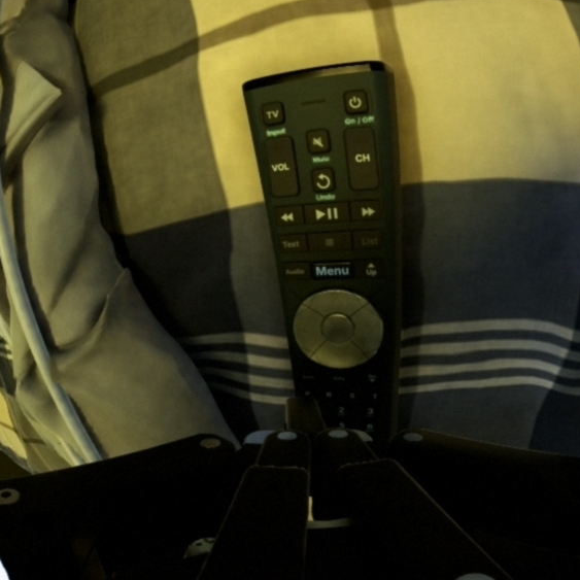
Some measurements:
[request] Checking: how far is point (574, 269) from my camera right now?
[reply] 98 mm
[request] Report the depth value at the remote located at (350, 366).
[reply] 123 mm
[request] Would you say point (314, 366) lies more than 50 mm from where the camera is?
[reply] yes
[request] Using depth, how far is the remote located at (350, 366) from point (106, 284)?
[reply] 111 mm
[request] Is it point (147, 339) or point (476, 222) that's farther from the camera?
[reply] point (147, 339)
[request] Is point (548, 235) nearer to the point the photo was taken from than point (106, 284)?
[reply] yes
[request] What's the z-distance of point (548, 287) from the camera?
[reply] 106 mm
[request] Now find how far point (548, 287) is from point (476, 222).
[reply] 44 mm
